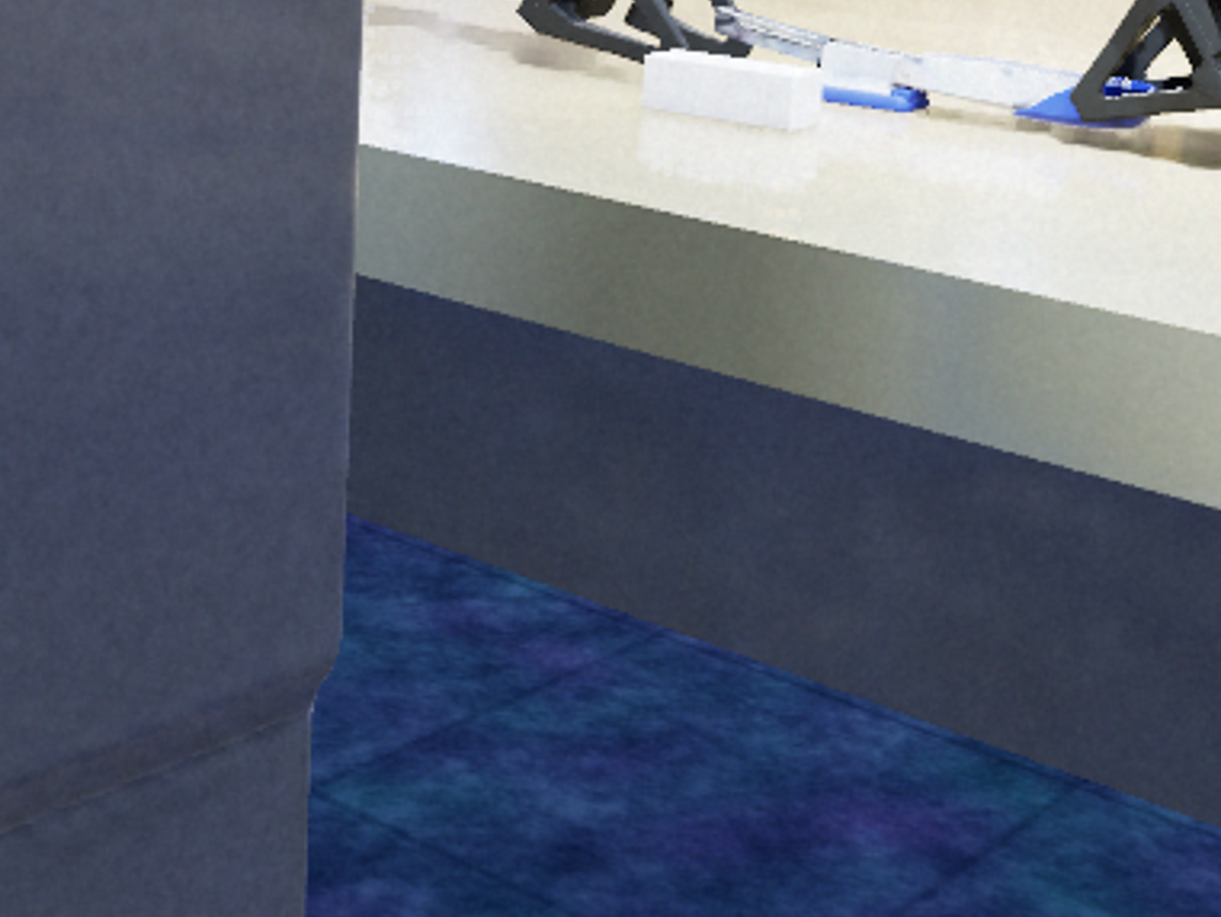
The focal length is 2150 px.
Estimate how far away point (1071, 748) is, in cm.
135.7
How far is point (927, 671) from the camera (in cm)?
141.3
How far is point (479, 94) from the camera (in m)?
0.975
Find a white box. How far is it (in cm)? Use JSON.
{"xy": [693, 81], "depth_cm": 95.1}
